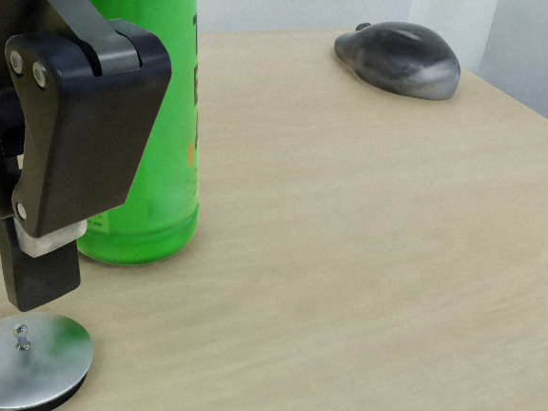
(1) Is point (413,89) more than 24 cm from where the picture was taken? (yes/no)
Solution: yes
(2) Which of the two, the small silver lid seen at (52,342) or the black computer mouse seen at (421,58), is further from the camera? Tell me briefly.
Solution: The black computer mouse, by depth.
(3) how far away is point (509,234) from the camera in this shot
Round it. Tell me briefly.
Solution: About 37 cm.
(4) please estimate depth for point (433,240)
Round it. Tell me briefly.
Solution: Somewhere near 36 cm.
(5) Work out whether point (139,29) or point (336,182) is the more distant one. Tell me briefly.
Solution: point (336,182)
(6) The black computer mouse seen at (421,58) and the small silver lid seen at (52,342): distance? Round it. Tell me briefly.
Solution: That's roughly 38 cm.
